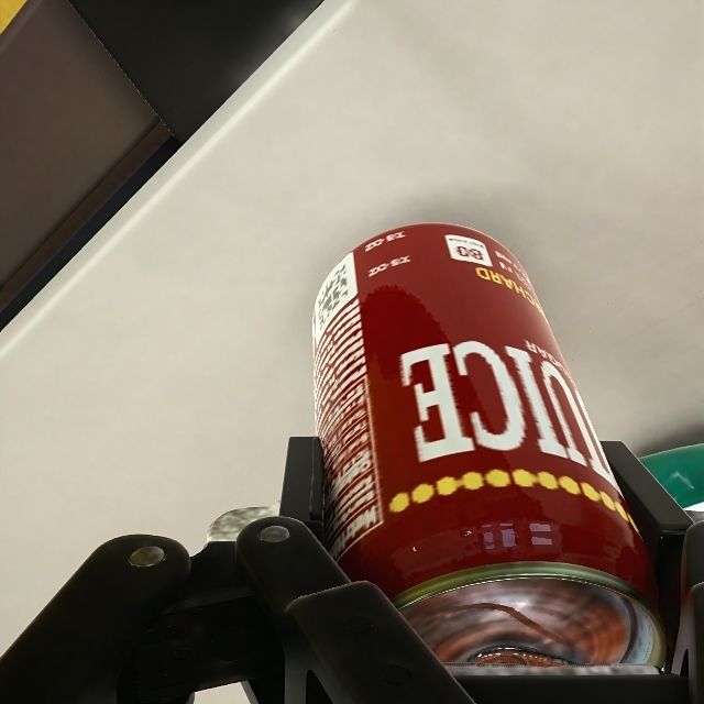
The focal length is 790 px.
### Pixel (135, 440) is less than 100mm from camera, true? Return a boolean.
false

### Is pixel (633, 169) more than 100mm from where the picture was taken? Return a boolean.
true

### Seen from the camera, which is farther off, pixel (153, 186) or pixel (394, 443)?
pixel (153, 186)

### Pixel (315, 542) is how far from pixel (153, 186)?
138mm

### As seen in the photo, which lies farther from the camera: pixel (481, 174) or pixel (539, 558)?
pixel (481, 174)

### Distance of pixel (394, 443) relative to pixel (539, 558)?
32mm

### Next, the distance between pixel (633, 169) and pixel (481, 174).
41mm

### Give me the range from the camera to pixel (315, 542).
117mm

